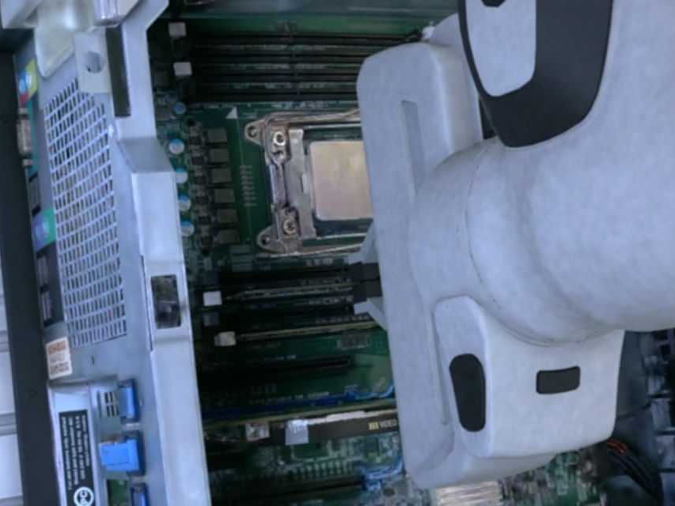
(1) Between the green ram module at (346, 326) and the point at (0, 419), how far is it?
Solution: 0.175 metres
(2) How far away from the viewer does the graphics card at (346, 418) sit?
Solution: 0.630 metres
(3) Depth of the point at (673, 381) from the viewer?
Solution: 0.756 metres
(4) Is it more than 0.3 metres from the camera to the green ram module at (346, 326)? Yes or no?
Solution: yes
(5) Estimate how far from the lens the point at (147, 319) is.
Solution: 0.513 metres
(6) How far back from the lens is the point at (139, 63)?
Solution: 0.541 metres
(7) Can you tell me which is farther away, the point at (127, 66) or the point at (0, 419)?
Solution: the point at (0, 419)
